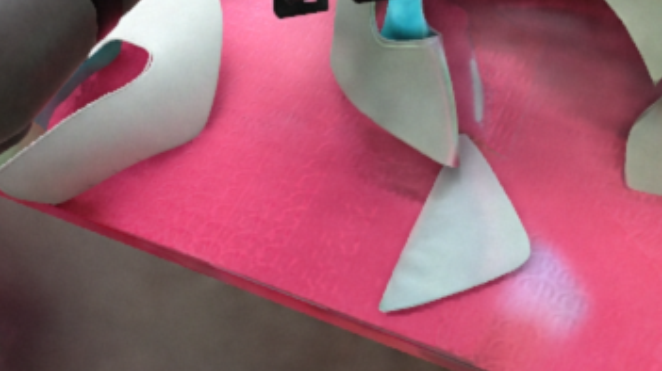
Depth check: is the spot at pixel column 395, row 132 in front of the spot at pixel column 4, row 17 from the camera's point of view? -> no
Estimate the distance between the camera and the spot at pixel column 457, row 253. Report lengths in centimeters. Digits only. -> 61.4
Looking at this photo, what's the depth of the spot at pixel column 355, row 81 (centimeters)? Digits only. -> 66.2
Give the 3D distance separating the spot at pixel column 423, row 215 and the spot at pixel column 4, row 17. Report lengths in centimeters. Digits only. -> 38.8
